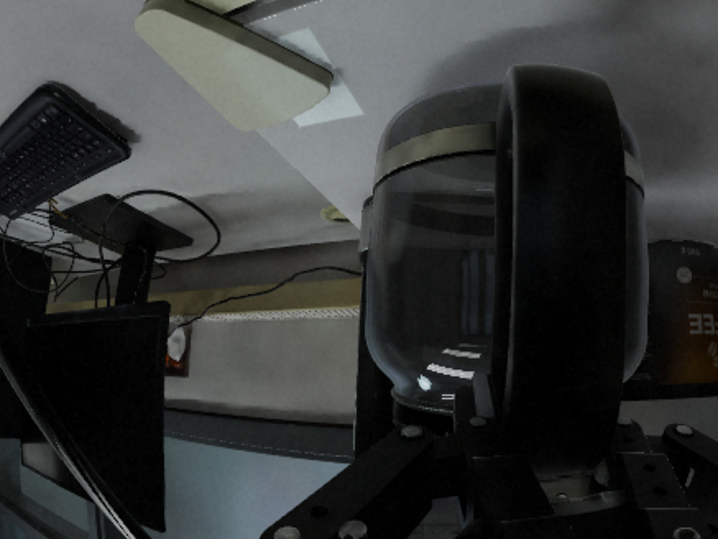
camera to the spot at (708,299) distance pls
=> Roughly 33.8 centimeters
How far from the camera would you say the spot at (124,449) is?
=> Roughly 58.2 centimeters
Guess how far the glass coffee pot @ (475,235) is from the lens.
=> Roughly 15.9 centimeters
How far away from the viewer does the black keyboard @ (48,165) sit?
=> Roughly 52.3 centimeters
For this image, determine the depth of the spot at (672,385).
=> Roughly 32.6 centimeters
I want to know how far the spot at (309,396) is from the camera.
=> Roughly 81.6 centimeters
Which has the larger distance to the camera, the spot at (656,340) or the spot at (288,262)?
=> The spot at (288,262)
What is the distance between the camera and the spot at (120,396)?
=> Roughly 60.9 centimeters
